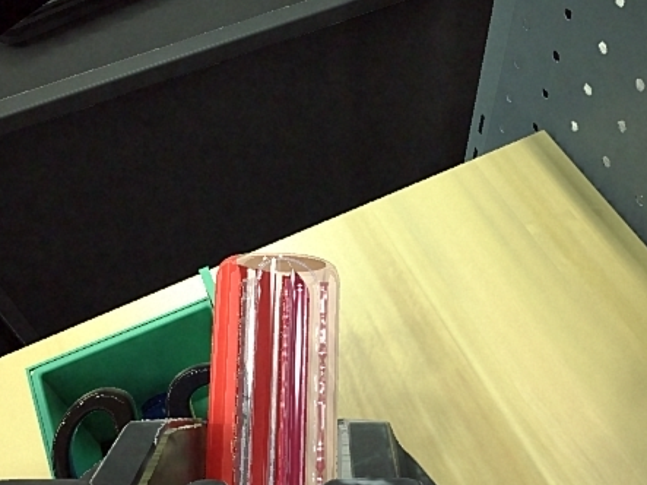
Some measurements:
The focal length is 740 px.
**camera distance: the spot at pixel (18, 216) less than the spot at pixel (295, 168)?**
yes

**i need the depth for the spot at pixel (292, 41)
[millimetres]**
In this image, the depth of the spot at pixel (292, 41) is roughly 629 mm.

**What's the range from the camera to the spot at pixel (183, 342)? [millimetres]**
The distance between the lens and the spot at pixel (183, 342) is 255 mm.

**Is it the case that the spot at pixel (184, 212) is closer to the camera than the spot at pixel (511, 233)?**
no

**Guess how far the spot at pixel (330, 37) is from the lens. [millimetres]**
From the viewpoint of this photo, the spot at pixel (330, 37) is 645 mm away.

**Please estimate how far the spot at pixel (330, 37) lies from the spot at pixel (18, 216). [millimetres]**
Taking depth into account, the spot at pixel (330, 37) and the spot at pixel (18, 216) are 315 mm apart.

